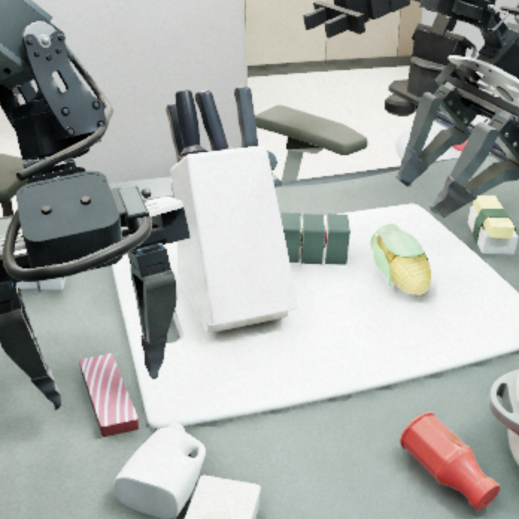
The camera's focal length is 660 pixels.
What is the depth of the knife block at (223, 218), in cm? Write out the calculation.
Real size ≈ 13.7 cm
Endpoints: (211, 152), (244, 324)
Size in the image = √((244 − 211)² + (324 − 152)²) = 175 px
Distance from the camera = focal length × real size ÷ size in the image = 660 × 13.7 ÷ 175 = 51.7 cm
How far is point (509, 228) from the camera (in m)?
0.611
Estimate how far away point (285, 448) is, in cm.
41.0
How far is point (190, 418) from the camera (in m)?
0.431
